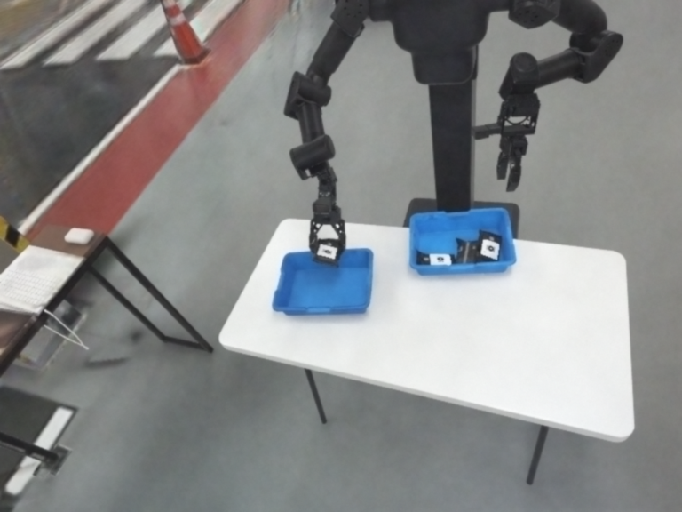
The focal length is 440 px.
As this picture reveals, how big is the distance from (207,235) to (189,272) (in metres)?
0.317

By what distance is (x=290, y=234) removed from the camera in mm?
1700

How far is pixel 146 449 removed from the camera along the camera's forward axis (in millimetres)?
2086

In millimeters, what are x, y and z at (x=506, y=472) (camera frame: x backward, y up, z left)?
(-1704, -843, -646)

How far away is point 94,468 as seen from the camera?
6.829 feet

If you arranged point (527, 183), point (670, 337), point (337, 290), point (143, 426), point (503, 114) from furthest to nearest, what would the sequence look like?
point (527, 183)
point (143, 426)
point (670, 337)
point (337, 290)
point (503, 114)

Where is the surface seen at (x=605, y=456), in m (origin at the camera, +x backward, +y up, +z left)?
(-1.668, -0.764, -1.008)

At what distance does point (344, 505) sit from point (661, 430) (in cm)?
126.4

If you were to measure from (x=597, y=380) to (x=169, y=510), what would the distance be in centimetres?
177.3

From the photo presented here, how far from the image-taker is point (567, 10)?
44.46 inches

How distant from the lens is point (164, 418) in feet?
7.115

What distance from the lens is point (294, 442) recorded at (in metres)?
1.956

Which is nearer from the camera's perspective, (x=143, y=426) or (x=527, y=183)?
(x=143, y=426)

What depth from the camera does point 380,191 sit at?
2.878 m

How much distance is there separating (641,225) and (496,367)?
5.401 ft

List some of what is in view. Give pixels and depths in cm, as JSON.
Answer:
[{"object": "desk", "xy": [20, 332], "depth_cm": 140.2}, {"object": "laptop", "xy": [43, 283], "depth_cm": 150.3}, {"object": "blue bin", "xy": [345, 282], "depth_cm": 149.0}, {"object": "black packet", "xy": [328, 256], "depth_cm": 135.1}, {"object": "white mouse", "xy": [73, 236], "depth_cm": 160.9}]

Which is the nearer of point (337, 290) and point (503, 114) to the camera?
point (503, 114)

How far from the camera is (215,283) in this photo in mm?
2675
